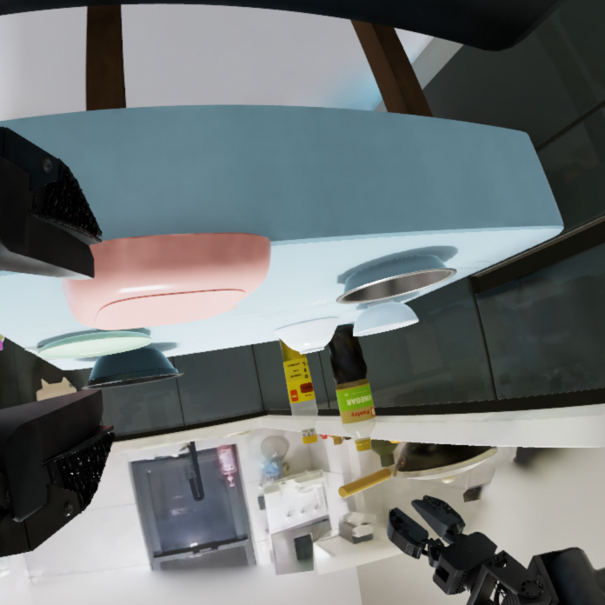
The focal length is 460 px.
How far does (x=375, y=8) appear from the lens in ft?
1.119

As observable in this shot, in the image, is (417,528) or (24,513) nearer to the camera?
(24,513)

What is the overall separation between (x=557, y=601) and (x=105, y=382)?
25.66 inches

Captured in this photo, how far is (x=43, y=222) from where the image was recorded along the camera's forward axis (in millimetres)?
130

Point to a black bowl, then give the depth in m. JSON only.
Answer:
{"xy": [104, 374], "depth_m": 0.590}

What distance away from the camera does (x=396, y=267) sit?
391mm

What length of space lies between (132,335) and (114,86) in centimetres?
25.5

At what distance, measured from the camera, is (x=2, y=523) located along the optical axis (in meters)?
0.090

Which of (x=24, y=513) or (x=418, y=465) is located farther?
(x=418, y=465)

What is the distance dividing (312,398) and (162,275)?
0.608 meters

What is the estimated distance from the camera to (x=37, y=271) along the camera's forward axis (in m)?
0.147

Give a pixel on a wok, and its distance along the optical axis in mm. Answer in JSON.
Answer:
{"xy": [411, 457], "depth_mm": 1212}

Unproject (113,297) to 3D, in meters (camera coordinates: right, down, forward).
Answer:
(-0.100, -0.003, 0.228)

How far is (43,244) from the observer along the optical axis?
0.129 metres

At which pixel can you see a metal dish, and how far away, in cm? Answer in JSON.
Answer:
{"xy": [390, 272], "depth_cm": 39.1}

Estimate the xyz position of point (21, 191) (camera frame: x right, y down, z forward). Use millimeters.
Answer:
(-82, -33, 114)

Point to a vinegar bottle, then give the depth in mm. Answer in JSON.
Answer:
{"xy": [354, 422], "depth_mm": 825}

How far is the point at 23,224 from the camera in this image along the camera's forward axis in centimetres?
11.5

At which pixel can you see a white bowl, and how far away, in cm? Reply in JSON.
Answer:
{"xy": [320, 336], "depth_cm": 70.6}

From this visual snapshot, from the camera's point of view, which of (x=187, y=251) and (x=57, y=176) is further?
(x=187, y=251)

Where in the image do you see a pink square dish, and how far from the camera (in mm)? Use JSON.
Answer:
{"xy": [162, 282], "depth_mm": 231}

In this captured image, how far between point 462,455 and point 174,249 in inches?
44.31

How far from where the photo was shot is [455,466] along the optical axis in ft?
3.683
